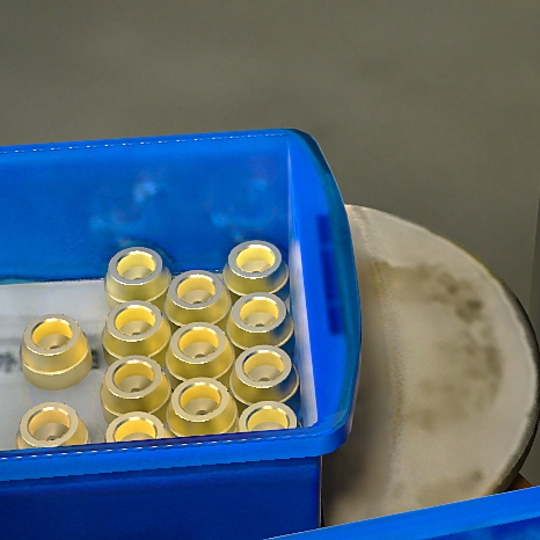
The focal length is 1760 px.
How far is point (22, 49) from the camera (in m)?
1.924
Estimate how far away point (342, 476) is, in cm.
97.7
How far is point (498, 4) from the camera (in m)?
1.985
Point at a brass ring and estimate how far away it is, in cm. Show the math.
Location: (50, 345)
Opposite edges: (56, 314), (56, 390)
Size in pixels = 390 − 314 = 76 px
Real size ≈ 4.4 cm
Depth = focal length × real size / size in pixels = 1760 × 4.4 / 76 = 101.9 cm
